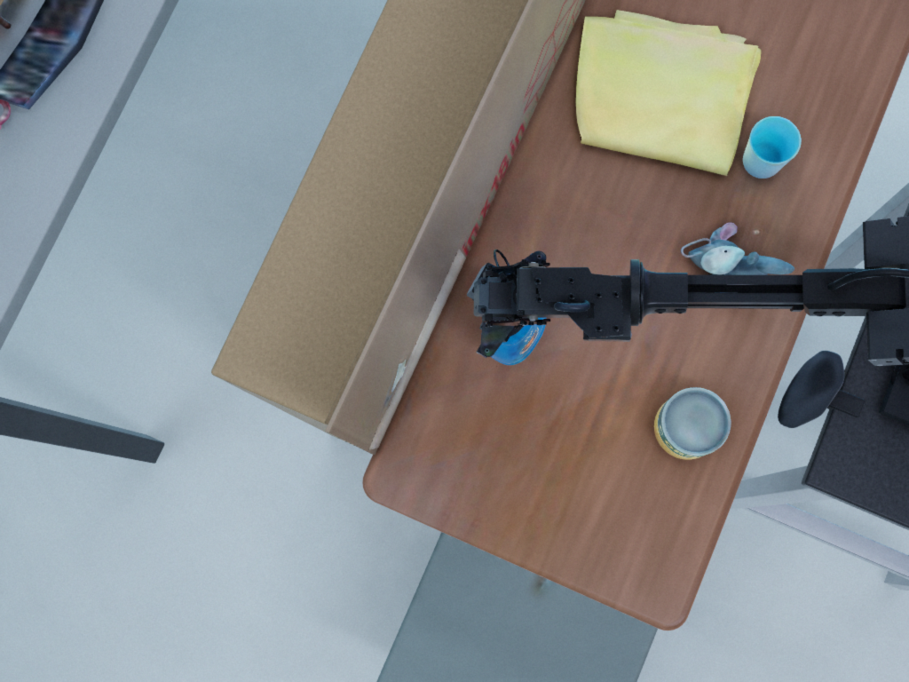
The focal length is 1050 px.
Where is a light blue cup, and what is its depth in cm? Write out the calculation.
Location: (765, 144)
Edges: (745, 169), (792, 123)
Span in pixels = √((792 − 745)² + (169 − 123)²) = 66 px
Real span ≈ 7.0 cm
Depth = focal length × real span / span in pixels = 1050 × 7.0 / 66 = 111.4 cm
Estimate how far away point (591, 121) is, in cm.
110.8
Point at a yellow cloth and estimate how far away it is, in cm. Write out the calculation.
Location: (694, 75)
Edges: (577, 68), (746, 106)
Span in pixels = √((746 − 577)² + (106 − 68)²) = 173 px
Real span ≈ 18.2 cm
Depth = focal length × real span / span in pixels = 1050 × 18.2 / 173 = 110.5 cm
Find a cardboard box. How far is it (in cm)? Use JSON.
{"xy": [375, 219], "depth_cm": 113.6}
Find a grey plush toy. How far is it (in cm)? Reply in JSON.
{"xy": [731, 260], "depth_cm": 104.7}
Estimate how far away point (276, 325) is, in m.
1.122
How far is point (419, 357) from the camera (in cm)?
108.1
